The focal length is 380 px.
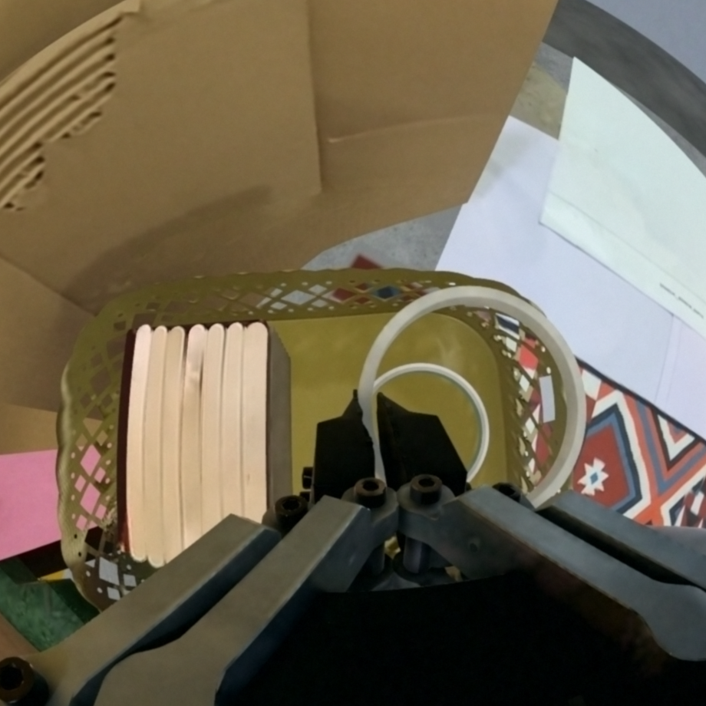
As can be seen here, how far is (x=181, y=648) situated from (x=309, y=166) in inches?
12.77

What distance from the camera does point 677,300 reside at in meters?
0.452

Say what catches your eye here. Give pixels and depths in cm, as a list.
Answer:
- white paper (680, 233): 48.6 cm
- olive basket (327, 355): 23.8 cm
- beige ring (564, 354): 13.1 cm

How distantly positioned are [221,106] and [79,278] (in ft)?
0.459

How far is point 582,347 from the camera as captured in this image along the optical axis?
433 millimetres

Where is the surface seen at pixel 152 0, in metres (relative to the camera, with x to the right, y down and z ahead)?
(-0.088, -0.157, 0.099)

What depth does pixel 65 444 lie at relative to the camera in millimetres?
163

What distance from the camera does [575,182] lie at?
1.612ft

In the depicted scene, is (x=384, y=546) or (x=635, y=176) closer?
(x=384, y=546)

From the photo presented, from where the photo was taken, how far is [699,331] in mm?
443

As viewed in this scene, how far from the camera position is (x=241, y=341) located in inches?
6.34

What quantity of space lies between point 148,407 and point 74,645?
0.477 feet

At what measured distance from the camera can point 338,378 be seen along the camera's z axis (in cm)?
23.4

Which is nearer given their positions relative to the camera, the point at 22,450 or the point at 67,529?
the point at 67,529

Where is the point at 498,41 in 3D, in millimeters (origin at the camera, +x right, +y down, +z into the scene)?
(118, -248, 216)

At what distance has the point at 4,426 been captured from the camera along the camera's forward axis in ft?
0.628

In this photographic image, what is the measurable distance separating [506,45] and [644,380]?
45.4 centimetres

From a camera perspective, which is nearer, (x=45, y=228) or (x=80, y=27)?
(x=80, y=27)
